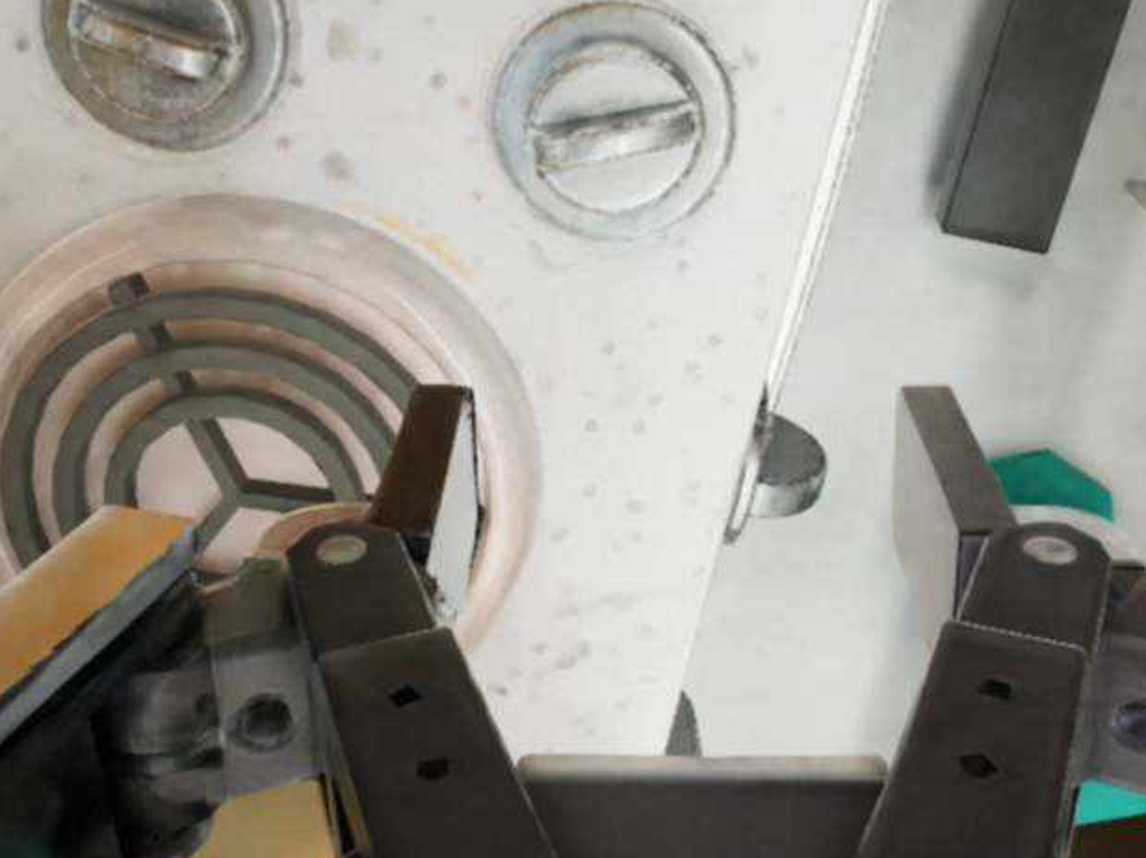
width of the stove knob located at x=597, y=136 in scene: 0.038 m
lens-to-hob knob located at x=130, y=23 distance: 0.290 m
